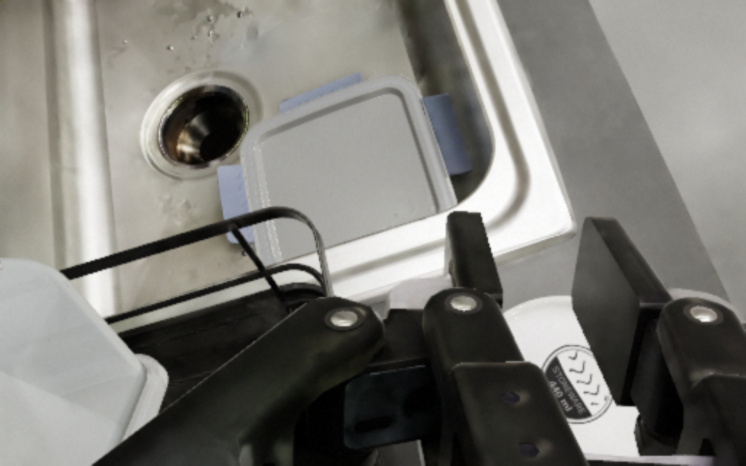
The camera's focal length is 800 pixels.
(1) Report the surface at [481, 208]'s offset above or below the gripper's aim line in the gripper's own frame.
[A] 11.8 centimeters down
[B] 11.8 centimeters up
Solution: [A] 11.8 centimeters down
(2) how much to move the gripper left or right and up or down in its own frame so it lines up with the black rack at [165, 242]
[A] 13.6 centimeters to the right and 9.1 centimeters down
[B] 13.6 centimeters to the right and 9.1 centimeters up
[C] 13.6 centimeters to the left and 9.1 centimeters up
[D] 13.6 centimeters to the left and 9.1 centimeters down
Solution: [D] 13.6 centimeters to the left and 9.1 centimeters down
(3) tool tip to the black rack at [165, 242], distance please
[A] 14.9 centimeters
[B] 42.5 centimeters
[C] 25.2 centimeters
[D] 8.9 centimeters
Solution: [C] 25.2 centimeters
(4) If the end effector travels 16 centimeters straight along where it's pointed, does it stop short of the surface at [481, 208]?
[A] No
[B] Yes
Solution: [B] Yes
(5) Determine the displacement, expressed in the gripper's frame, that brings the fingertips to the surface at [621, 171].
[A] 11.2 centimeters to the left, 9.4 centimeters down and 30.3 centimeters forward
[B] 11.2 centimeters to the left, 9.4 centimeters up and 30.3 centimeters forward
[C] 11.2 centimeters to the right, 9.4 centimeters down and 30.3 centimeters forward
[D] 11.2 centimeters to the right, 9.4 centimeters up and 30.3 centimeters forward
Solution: [C] 11.2 centimeters to the right, 9.4 centimeters down and 30.3 centimeters forward
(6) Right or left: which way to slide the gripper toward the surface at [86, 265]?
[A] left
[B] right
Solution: [A] left
